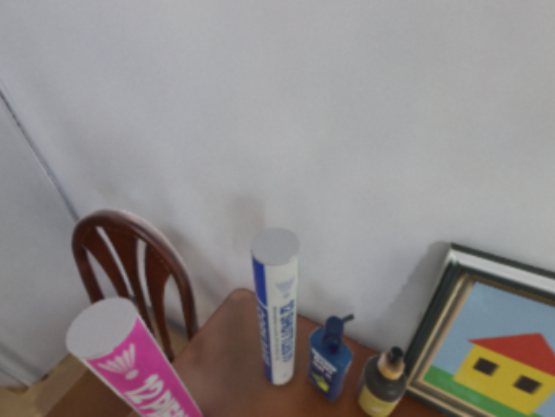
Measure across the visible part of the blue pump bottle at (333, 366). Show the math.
True size ≈ 7.3 cm
Endpoints: (309, 358), (348, 371)
Size in pixels = √((348 − 309)² + (371 − 358)²) = 41 px
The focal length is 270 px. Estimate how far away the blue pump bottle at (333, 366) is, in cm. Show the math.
Depth = focal length × true size / size in pixels = 270 × 7.3 / 41 = 48.1 cm
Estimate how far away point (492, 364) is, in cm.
45.6
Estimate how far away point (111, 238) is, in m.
0.760
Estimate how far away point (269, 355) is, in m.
0.518
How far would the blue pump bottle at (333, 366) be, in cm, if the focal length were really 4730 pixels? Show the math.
Depth = focal length × true size / size in pixels = 4730 × 7.3 / 41 = 842.2 cm
